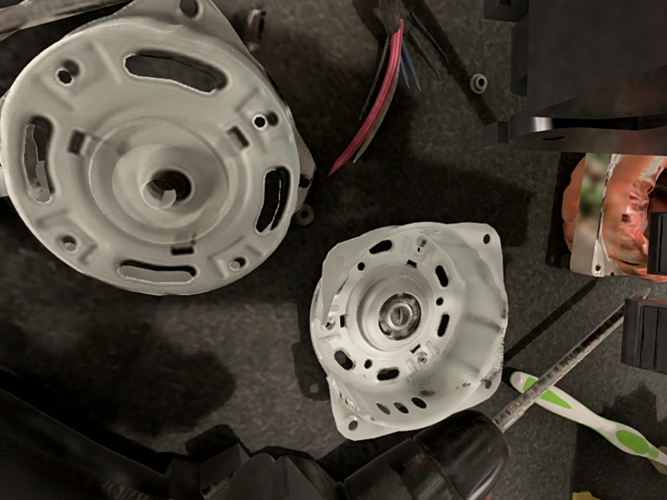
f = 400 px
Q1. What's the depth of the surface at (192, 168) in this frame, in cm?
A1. ~10.7 centimeters

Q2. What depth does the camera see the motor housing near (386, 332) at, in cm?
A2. ~17.1 centimeters

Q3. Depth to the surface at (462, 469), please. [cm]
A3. ~15.9 centimeters

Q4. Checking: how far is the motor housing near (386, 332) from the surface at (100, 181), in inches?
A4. ~4.7 inches

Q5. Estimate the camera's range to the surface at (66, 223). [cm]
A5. ~11.1 centimeters

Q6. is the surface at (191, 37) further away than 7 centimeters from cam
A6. yes

